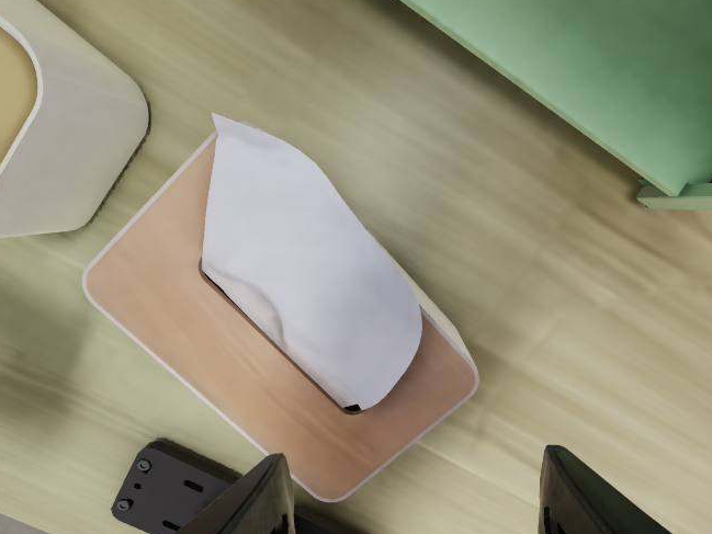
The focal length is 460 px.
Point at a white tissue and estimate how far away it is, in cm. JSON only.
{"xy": [296, 225], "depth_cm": 20.7}
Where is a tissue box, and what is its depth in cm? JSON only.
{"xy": [103, 110], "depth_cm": 24.1}
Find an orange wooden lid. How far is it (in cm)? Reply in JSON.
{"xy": [304, 424], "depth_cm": 25.5}
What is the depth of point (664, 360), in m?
0.346
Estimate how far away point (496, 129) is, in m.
0.295
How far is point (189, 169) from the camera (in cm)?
21.5
